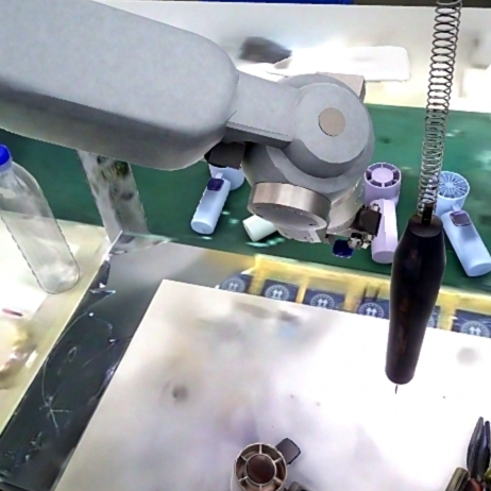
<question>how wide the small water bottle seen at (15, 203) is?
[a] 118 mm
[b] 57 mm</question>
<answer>b</answer>
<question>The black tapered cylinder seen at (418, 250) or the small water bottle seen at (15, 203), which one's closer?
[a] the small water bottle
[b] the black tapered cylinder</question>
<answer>b</answer>
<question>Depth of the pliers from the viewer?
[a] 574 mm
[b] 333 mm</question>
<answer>a</answer>
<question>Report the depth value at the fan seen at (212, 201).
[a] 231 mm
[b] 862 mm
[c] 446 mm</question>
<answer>b</answer>
